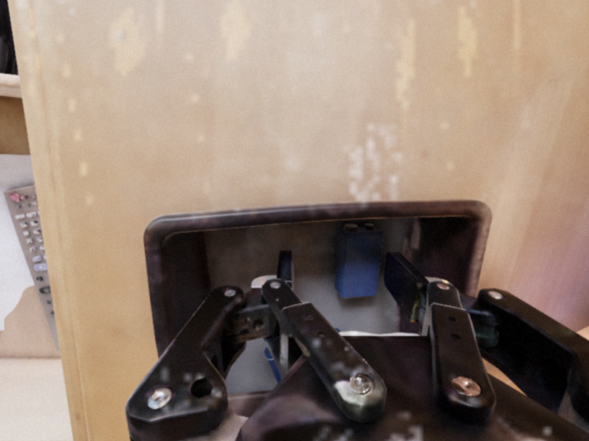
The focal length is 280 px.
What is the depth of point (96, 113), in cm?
15.2
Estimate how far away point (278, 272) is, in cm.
13.5
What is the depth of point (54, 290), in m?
0.18
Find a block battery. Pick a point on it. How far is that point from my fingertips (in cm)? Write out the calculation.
Where the fingertips would meet: at (337, 263), depth ≈ 16.9 cm
Block battery: at (355, 249), depth ≈ 17.5 cm
Forward = object depth − fingertip depth = 17.5 − 16.9 = 0.6 cm
Right of the fingertips ≈ 1.2 cm
Down from the fingertips ≈ -0.8 cm
Total distance = √(forward² + right² + down²) = √(0.6² + 1.2² + (-0.8)²) = 1.6 cm
